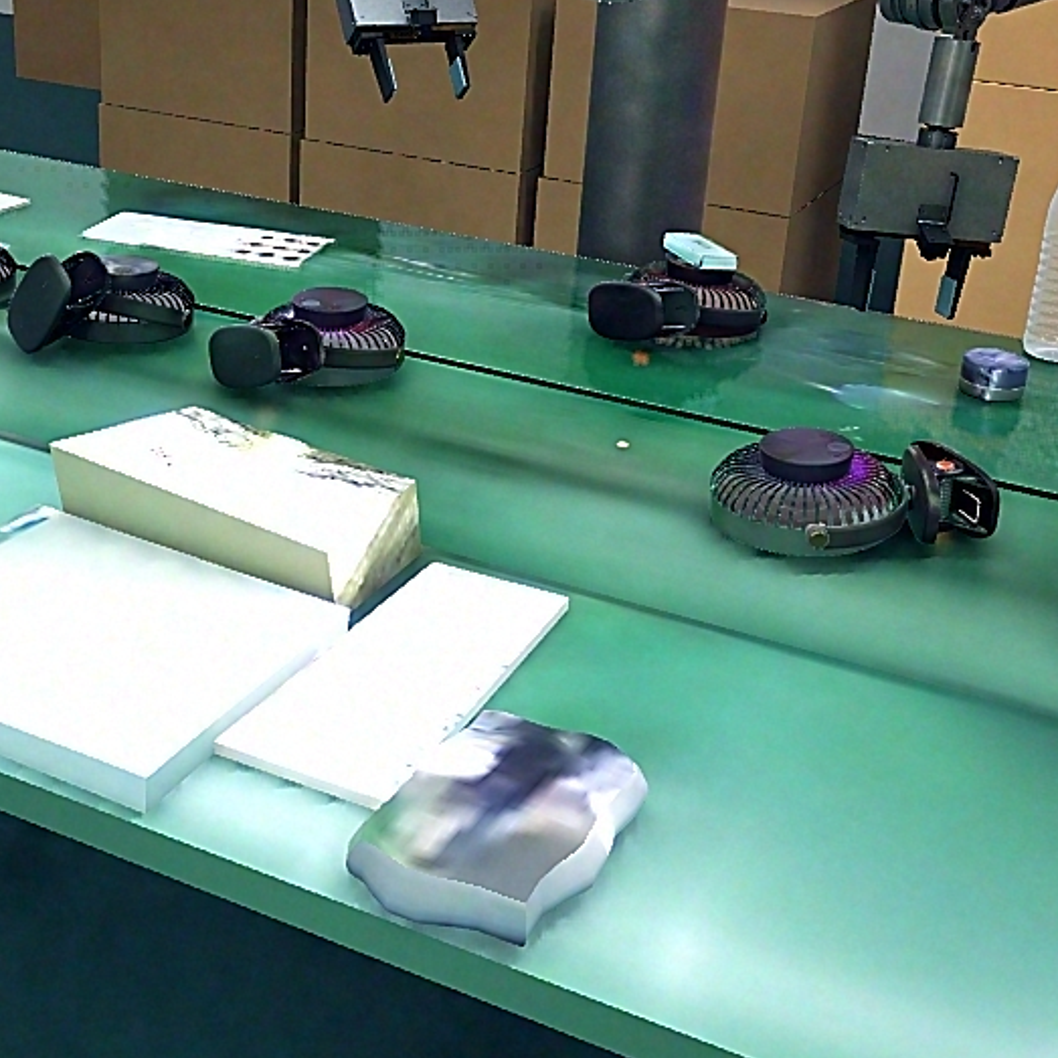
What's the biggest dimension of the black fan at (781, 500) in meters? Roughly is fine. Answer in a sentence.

Taking its longest dimension, the black fan at (781, 500) measures about 0.22 m.

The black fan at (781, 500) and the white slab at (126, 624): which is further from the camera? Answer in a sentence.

Of the black fan at (781, 500) and the white slab at (126, 624), the camera is farther from the black fan.

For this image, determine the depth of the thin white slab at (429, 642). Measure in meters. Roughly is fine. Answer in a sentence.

The range from the camera to the thin white slab at (429, 642) is 1.20 m.

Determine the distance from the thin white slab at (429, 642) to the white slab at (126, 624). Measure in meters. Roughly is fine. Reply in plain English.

Straight-line distance, the thin white slab at (429, 642) to the white slab at (126, 624): 0.21 m.

